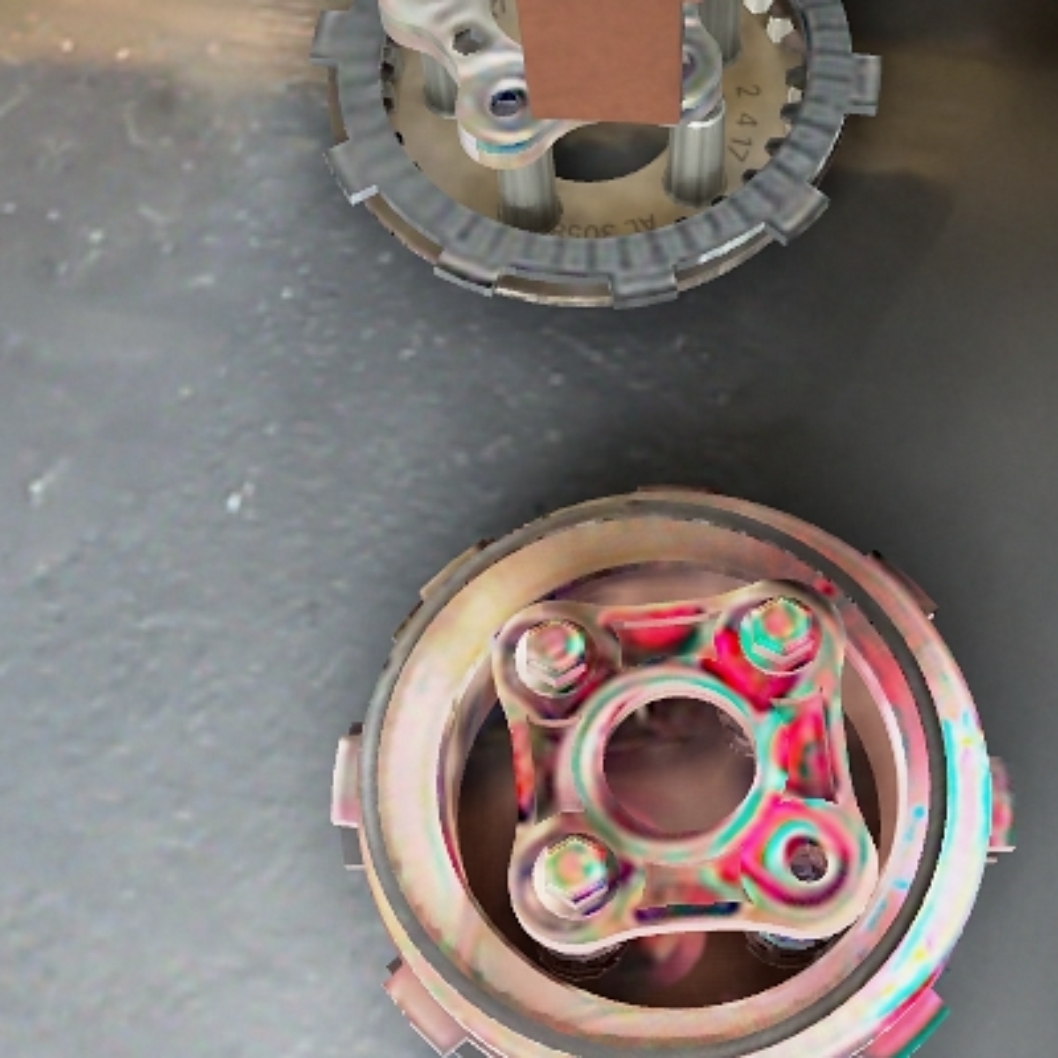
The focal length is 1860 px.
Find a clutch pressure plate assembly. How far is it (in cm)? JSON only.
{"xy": [559, 768], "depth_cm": 29.8}
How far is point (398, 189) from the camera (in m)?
0.383
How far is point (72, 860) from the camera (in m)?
0.347
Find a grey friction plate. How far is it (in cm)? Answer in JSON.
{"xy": [831, 83], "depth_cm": 38.7}
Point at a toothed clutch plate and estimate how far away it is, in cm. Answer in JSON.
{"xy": [551, 292], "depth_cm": 37.5}
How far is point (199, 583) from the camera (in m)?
0.368
